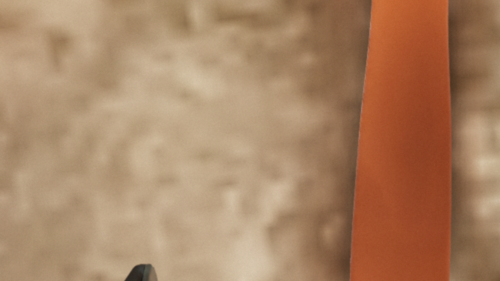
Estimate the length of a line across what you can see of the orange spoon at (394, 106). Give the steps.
Actual size: about 1.9 cm
Endpoints: (361, 106), (450, 108)
Size in the image = sqrt((450 - 361)^2 + (108 - 106)^2) = 89 px
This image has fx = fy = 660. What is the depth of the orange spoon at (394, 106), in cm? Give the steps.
Depth = focal length * actual size / size in the image = 660 * 1.9 / 89 = 14.1 cm
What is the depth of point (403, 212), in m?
0.149
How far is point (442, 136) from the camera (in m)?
0.145
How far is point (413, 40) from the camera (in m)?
0.144
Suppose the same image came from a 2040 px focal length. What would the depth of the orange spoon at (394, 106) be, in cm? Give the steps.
Depth = focal length * actual size / size in the image = 2040 * 1.9 / 89 = 43.6 cm
